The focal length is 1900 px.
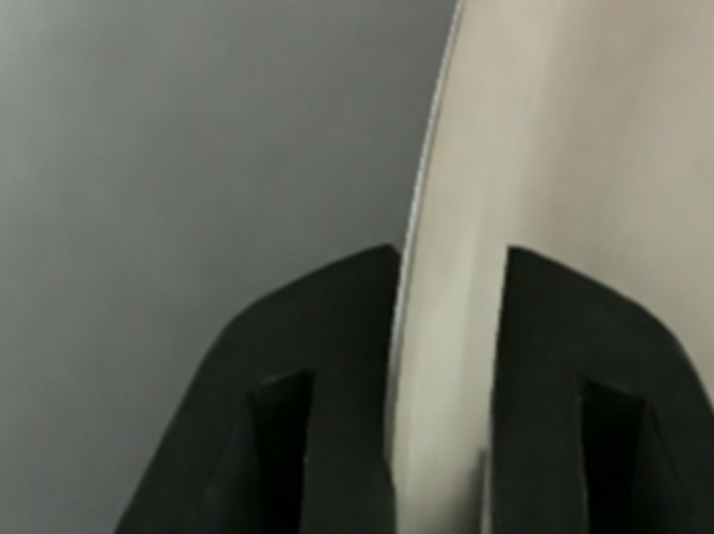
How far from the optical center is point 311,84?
0.157 metres

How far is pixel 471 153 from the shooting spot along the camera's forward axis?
73mm

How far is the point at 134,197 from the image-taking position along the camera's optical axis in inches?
6.00

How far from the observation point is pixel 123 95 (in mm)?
154

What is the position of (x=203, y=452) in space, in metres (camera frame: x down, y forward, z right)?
(0.007, 0.072, -0.006)

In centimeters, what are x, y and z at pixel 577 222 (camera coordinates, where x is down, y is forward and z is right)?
(-0.2, 10.0, 1.2)

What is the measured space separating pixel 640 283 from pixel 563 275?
0.024m

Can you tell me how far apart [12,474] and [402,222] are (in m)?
0.037

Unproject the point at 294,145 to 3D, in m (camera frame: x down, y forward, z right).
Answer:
(-0.010, 0.156, -0.005)

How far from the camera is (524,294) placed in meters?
0.080

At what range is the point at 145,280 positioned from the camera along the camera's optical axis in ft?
0.496

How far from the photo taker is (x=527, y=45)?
0.245ft

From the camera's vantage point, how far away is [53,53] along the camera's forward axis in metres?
0.154

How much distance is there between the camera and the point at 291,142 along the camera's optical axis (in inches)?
6.13
